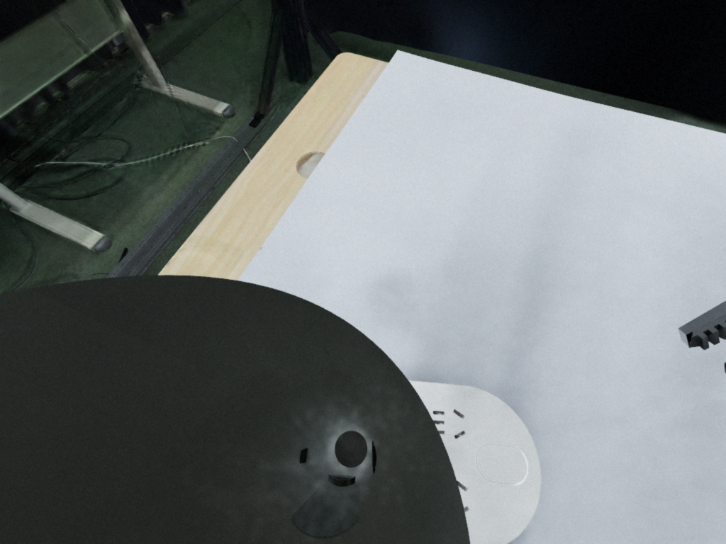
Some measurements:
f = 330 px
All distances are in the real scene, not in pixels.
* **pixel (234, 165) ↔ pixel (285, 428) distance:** 136.8 centimetres.
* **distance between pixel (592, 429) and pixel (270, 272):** 32.9 centimetres.
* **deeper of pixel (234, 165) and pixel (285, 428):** Pixel (234, 165).
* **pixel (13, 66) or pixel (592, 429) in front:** Pixel (592, 429).
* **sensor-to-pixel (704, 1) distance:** 82.1 centimetres.
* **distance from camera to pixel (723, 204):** 38.4 centimetres.
